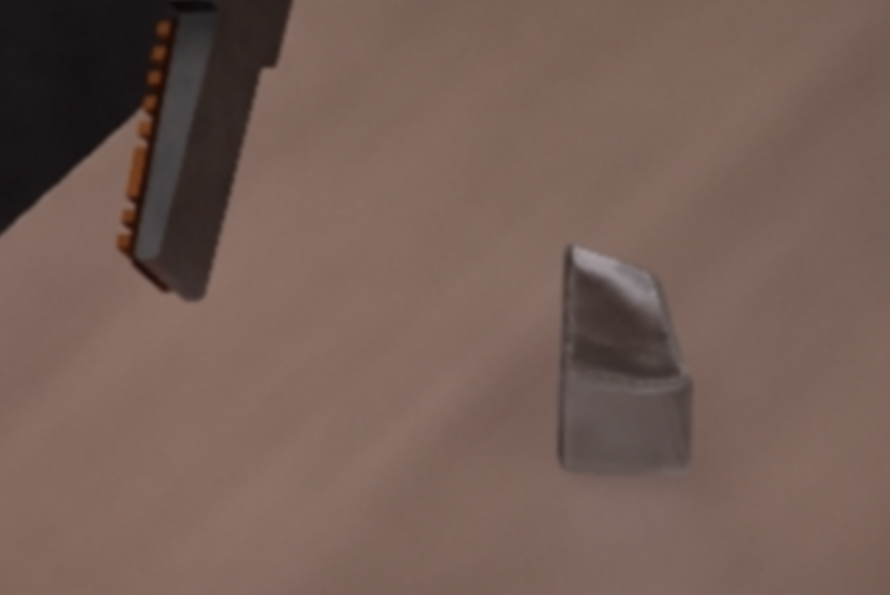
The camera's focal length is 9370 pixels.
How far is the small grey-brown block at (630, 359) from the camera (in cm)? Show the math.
True span ~ 2.3 cm
Edge pixels: (561, 359), (683, 359)
Span in the image = 683 - 561 = 122 px
Depth = focal length * true span / span in the image = 9370 * 2.3 / 122 = 176.6 cm
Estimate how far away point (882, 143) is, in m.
1.83
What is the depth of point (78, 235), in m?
1.82
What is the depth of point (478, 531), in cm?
173.8
